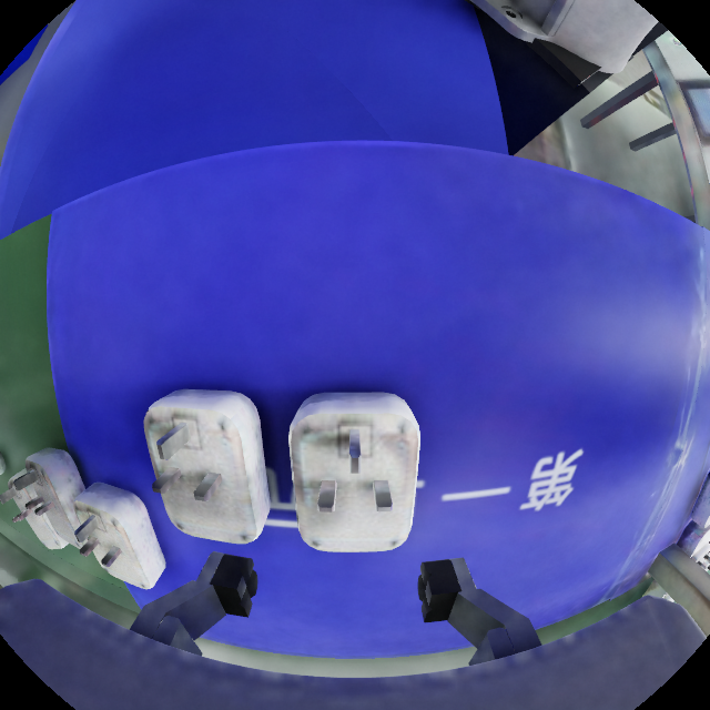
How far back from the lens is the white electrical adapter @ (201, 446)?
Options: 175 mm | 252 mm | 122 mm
122 mm
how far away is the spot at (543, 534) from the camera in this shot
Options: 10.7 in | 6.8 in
6.8 in
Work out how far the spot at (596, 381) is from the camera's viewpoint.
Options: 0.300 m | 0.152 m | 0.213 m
0.152 m
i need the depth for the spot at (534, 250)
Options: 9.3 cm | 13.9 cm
13.9 cm
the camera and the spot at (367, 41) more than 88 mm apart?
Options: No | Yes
Yes
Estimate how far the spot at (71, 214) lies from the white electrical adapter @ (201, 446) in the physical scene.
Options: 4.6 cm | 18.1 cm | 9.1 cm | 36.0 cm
18.1 cm
